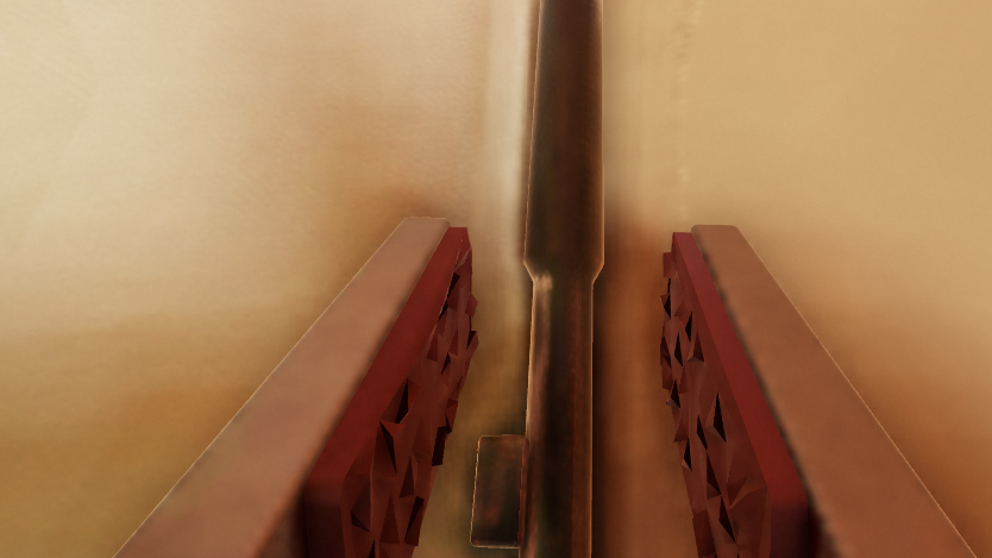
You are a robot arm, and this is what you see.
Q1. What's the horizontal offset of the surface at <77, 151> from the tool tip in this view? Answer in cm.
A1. My estimate is 7.1 centimetres left.

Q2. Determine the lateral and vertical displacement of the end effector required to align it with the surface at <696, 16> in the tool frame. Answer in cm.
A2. The gripper should go 2.2 centimetres right and 2.9 centimetres up.

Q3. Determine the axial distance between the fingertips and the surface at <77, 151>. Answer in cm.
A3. 2.0 centimetres from the fingertips.

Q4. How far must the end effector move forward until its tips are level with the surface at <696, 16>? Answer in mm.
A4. Still 55 millimetres.

